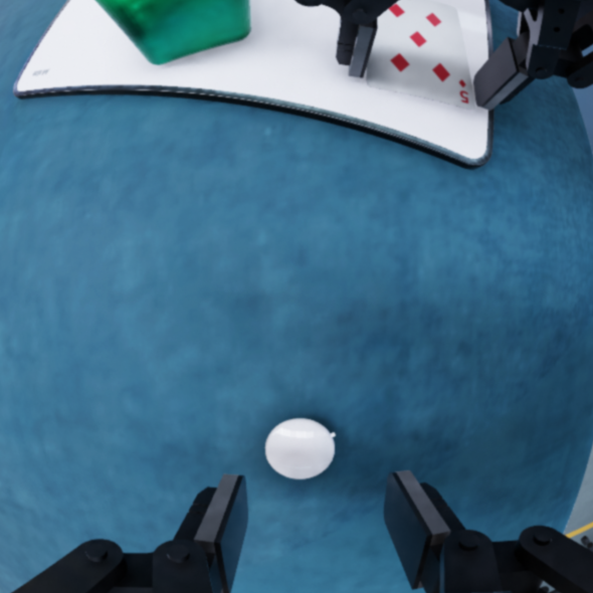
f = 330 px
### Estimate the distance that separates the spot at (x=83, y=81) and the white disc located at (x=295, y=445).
21.7 centimetres

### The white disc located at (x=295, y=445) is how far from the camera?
12.5 centimetres

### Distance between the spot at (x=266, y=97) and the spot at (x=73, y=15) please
17.5 centimetres

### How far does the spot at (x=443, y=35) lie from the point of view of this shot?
12.8 centimetres

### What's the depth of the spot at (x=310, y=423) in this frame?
12.7 centimetres

